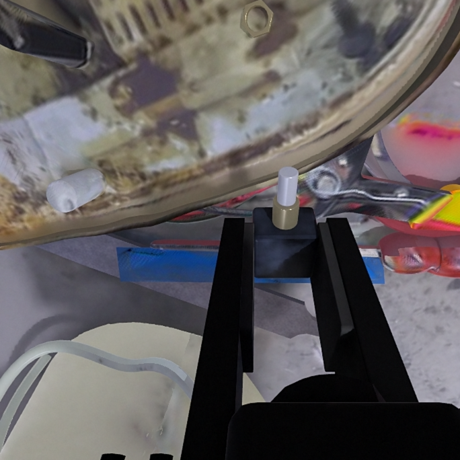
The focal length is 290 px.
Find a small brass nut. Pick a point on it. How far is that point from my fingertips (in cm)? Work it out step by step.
Where the fingertips would meet: at (283, 248), depth ≈ 10.4 cm
Small brass nut: at (257, 3), depth ≈ 10.5 cm
Forward = object depth − fingertip depth = 10.5 − 10.4 = 0.1 cm
Right of the fingertips ≈ -0.9 cm
Down from the fingertips ≈ -8.8 cm
Total distance = √(forward² + right² + down²) = √(0.1² + (-0.9)² + (-8.8)²) = 8.8 cm
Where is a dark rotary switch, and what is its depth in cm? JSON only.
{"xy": [274, 238], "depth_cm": 9.2}
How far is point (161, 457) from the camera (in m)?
0.047
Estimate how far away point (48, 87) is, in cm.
13.9
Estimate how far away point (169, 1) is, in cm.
11.3
